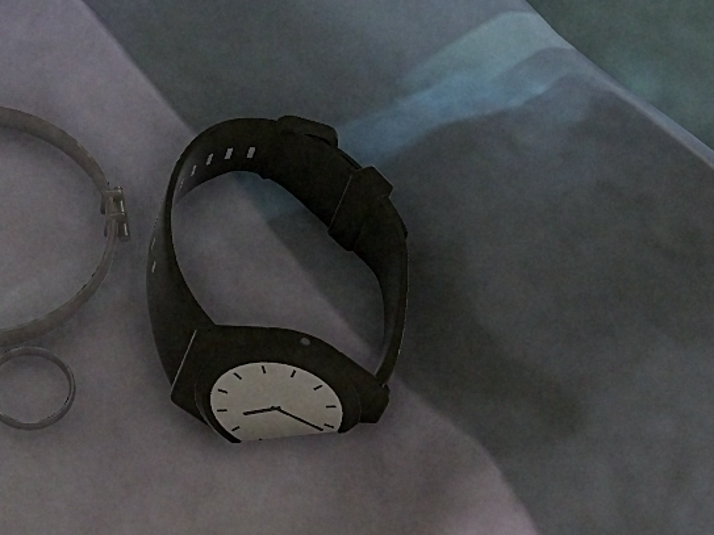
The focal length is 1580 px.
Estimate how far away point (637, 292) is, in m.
0.337
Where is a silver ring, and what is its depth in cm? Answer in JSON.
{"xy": [0, 358], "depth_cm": 31.9}
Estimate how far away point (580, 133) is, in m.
0.364
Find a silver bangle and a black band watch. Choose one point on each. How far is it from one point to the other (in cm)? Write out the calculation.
Silver bangle: pixel (49, 324), depth ≈ 32.2 cm
Black band watch: pixel (297, 383), depth ≈ 30.2 cm
Difference in the image plane ≈ 5.1 cm
Depth difference = 32.2 − 30.2 = 2.0 cm
Total distance = √(difference in the image plane² + depth difference²) = √(5.1² + 2.0²) = 5.5 cm
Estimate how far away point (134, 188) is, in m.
0.347
